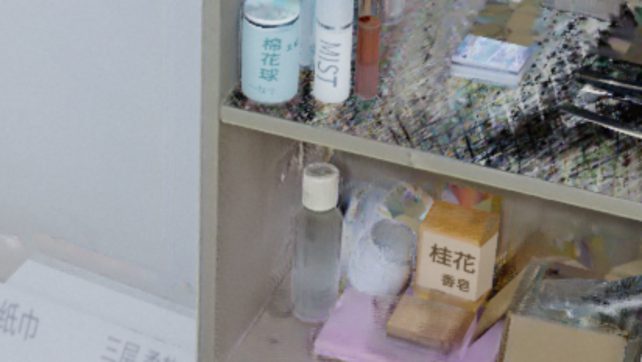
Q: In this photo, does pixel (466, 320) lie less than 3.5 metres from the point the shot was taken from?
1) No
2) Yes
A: 2) Yes
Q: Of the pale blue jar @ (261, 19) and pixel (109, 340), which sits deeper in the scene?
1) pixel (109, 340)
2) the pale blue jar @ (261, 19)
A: 1) pixel (109, 340)
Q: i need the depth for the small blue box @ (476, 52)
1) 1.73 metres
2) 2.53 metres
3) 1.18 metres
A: 1) 1.73 metres
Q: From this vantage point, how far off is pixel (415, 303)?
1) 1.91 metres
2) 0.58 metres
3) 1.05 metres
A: 1) 1.91 metres
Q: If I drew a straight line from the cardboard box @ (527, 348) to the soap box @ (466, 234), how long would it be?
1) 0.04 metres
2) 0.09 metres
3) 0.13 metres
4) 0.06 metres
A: 3) 0.13 metres
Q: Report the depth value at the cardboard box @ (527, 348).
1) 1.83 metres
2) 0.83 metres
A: 1) 1.83 metres
